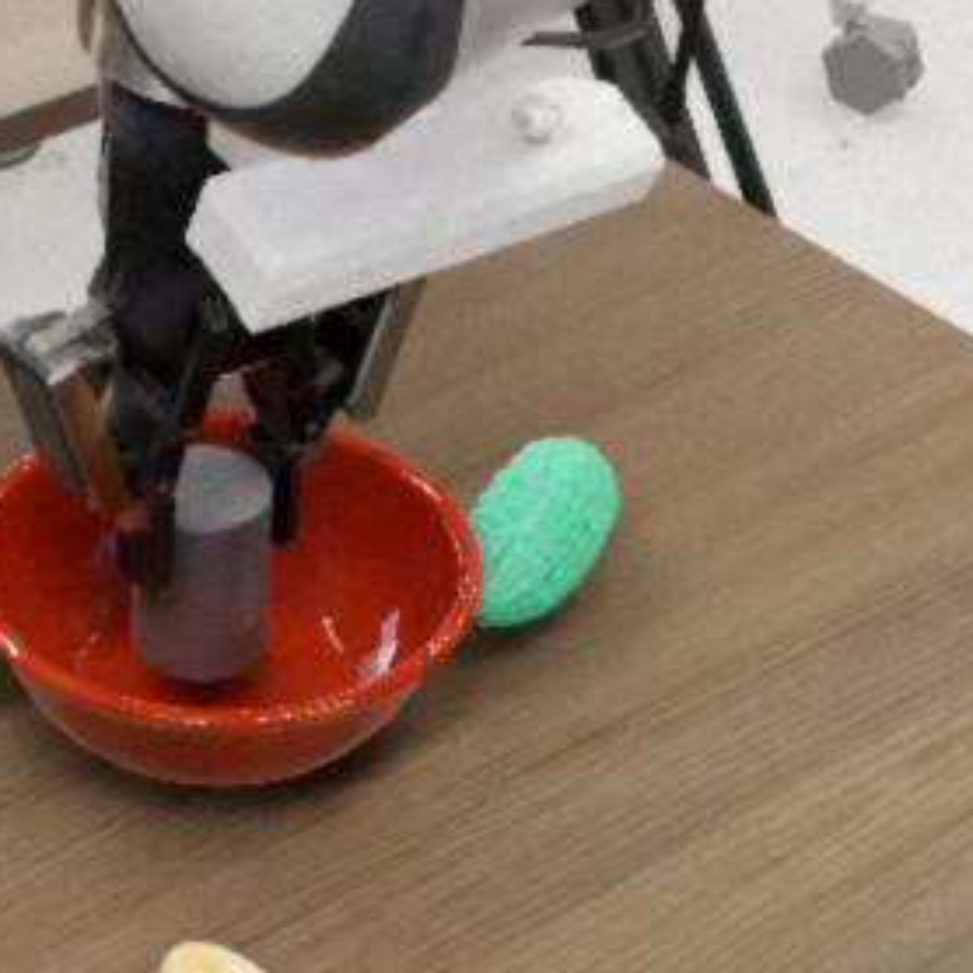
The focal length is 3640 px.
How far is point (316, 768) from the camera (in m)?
1.115
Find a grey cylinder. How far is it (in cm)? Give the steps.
Pixel: (208, 596)
Opposite edges: (199, 681), (205, 444)
Apparent size = sqrt((205 - 199)^2 + (681 - 444)^2) = 237 px
Actual size: about 7.3 cm
Distance = focal length * actual size / apparent size = 3640 * 7.3 / 237 = 112.1 cm
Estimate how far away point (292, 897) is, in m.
1.067
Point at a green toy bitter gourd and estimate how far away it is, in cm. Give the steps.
Pixel: (575, 488)
Opposite edges: (490, 490), (580, 580)
Apparent size = sqrt((580 - 490)^2 + (580 - 490)^2) = 127 px
Actual size: about 4.2 cm
Distance = focal length * actual size / apparent size = 3640 * 4.2 / 127 = 120.4 cm
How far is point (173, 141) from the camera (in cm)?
99.5
